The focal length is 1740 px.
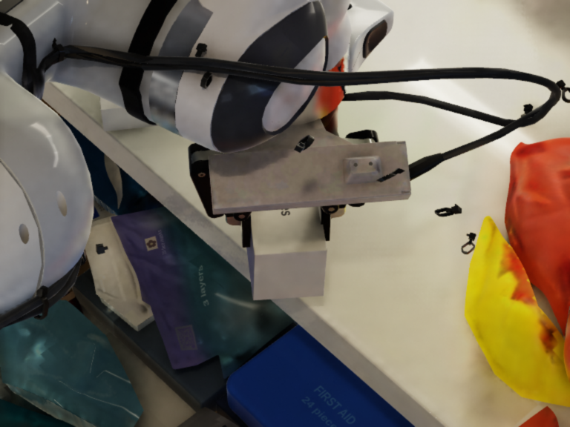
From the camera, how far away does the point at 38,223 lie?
847 mm

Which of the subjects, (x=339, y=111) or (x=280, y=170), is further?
(x=339, y=111)

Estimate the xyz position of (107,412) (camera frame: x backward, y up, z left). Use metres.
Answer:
(-1.521, -0.174, 0.154)

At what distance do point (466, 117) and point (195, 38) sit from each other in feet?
1.743

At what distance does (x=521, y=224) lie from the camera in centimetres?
143.0

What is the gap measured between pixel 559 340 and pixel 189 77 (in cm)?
45.0

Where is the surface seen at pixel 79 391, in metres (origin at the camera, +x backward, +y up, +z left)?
(-1.527, -0.156, 0.180)

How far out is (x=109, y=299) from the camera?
1587 mm

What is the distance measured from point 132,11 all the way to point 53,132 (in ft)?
0.617

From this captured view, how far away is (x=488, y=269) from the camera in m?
1.415

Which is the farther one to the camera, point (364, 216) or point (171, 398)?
point (171, 398)

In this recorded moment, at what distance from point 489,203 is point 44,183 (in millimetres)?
675

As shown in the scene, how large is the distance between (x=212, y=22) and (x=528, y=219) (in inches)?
18.57

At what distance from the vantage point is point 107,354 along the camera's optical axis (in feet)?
5.112

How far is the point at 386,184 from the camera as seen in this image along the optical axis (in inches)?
45.57

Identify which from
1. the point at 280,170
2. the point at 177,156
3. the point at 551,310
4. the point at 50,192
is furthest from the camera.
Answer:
the point at 177,156

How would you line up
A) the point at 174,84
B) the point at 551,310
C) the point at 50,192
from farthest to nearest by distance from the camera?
1. the point at 551,310
2. the point at 174,84
3. the point at 50,192

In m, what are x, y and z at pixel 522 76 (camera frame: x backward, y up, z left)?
(-1.049, 0.082, -0.143)

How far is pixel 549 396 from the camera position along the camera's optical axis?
1344mm

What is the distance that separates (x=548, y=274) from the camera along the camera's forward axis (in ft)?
4.541

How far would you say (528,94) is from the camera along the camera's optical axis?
1.539 m

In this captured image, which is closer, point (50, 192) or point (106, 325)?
point (50, 192)

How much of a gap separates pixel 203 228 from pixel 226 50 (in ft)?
1.505
